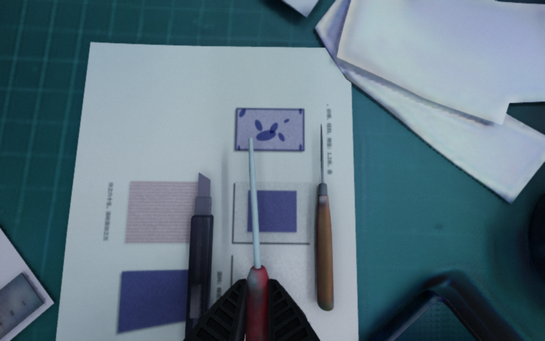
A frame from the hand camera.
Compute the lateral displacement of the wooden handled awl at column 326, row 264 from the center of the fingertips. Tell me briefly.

Close to 1.8 inches to the right.

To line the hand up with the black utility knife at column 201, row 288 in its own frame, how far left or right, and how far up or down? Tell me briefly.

It's 1.6 inches to the left and 0.4 inches down.

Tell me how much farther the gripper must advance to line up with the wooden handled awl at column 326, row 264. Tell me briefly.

It's 0.8 inches.

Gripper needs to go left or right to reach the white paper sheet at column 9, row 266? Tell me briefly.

Left, no doubt.

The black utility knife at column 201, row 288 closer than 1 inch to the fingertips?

No.

